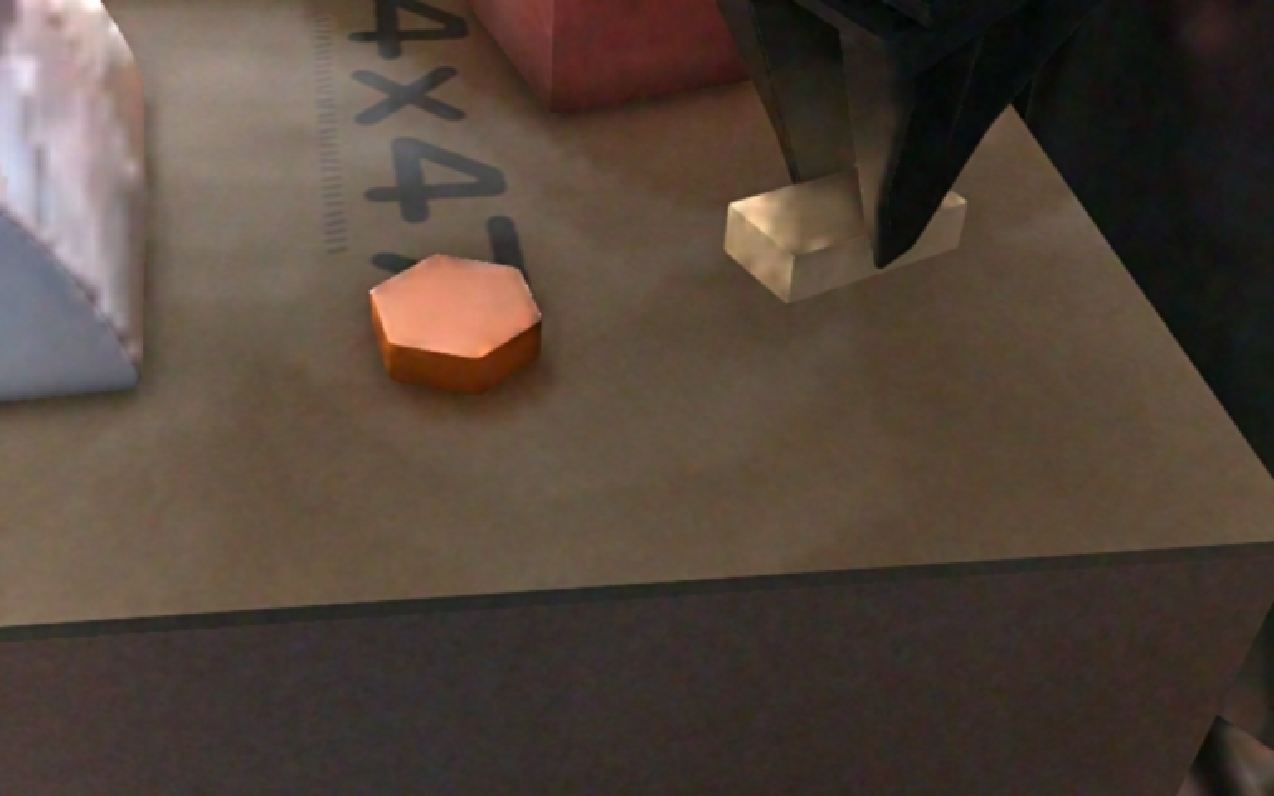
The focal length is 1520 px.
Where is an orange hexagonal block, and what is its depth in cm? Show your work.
Position in the image: (483, 309)
Edges: (371, 310), (540, 339)
Size in pixels = sqrt((540 - 371)^2 + (339 - 310)^2) = 171 px
Real size: about 5.1 cm
Depth = focal length * real size / size in pixels = 1520 * 5.1 / 171 = 45.3 cm
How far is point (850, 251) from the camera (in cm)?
38.4
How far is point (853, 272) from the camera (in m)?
0.390
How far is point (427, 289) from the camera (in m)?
0.466
